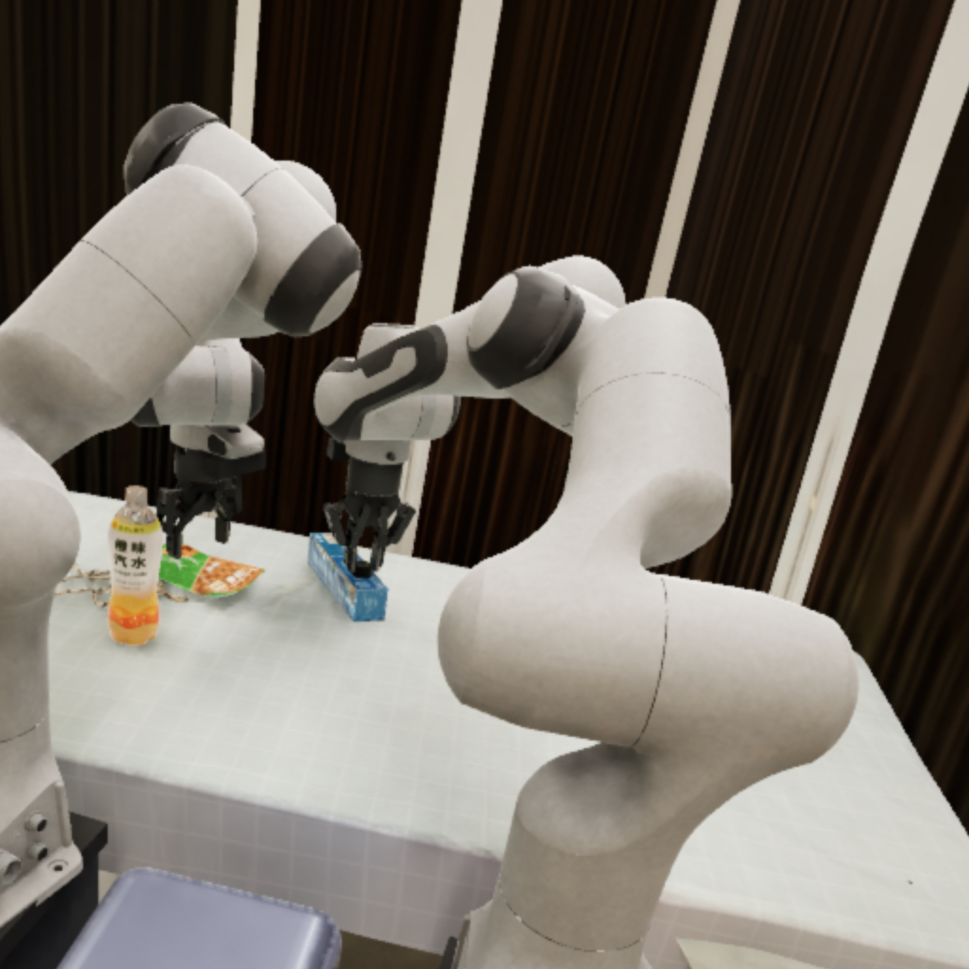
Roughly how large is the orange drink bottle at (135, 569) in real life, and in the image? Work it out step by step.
True size ≈ 20.7 cm
Edges: (135, 485), (135, 646)
Size in pixels = 646 − 485 = 161 px
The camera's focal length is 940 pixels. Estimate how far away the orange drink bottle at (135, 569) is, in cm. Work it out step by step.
Distance = focal length × true size ÷ size in pixels = 940 × 20.7 ÷ 161 = 120.9 cm
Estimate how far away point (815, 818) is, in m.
1.07
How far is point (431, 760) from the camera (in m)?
1.07
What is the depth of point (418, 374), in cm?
98.6
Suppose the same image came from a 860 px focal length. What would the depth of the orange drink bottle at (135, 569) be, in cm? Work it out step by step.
Distance = focal length × true size ÷ size in pixels = 860 × 20.7 ÷ 161 = 110.6 cm
